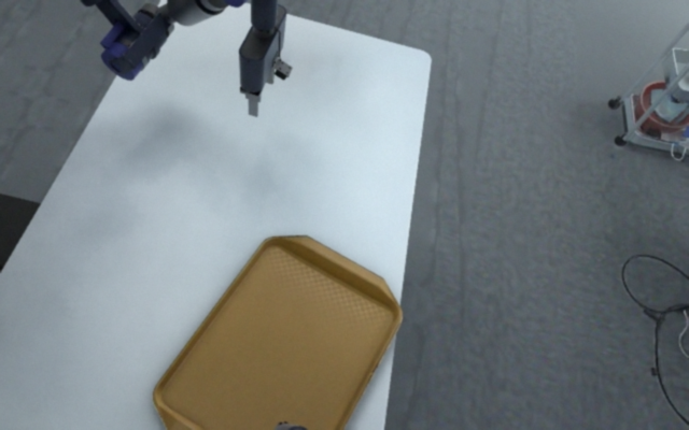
The golden-brown tray near (249, 354) is at a depth of 111cm.
Along the camera's viewing axis, the surface at (190, 404) is 105cm out.
The distance from the camera to the surface at (366, 320) is 118cm.
Along the camera's viewing axis, the surface at (281, 327) is 114cm out.
